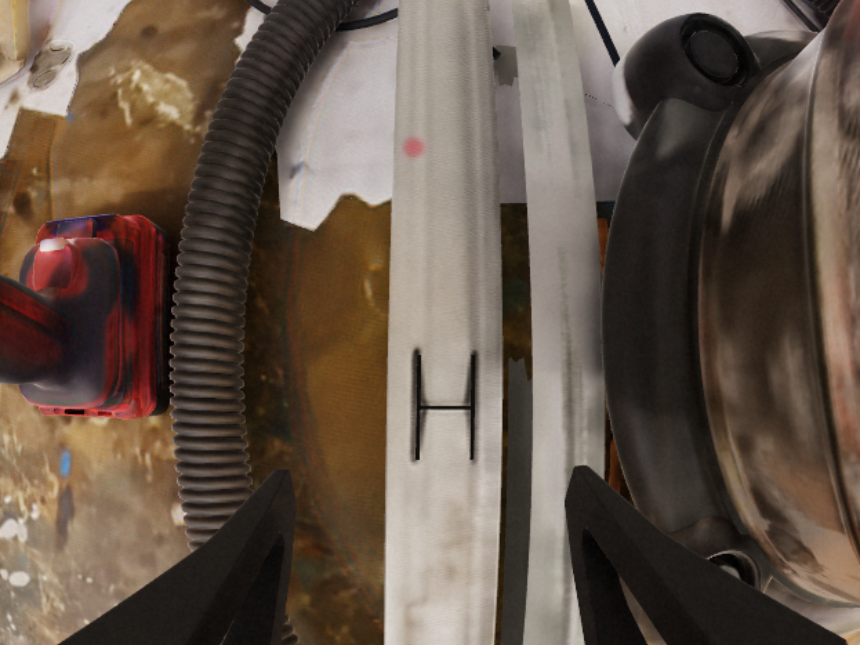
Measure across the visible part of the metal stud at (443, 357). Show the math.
True size ≈ 5.0 cm
Opposite edges: (388, 357), (502, 359)
Size in pixels = √((502 - 388)² + (359 - 357)²) = 114 px
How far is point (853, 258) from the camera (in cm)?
11.2
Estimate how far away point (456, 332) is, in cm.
23.2
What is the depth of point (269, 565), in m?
0.098
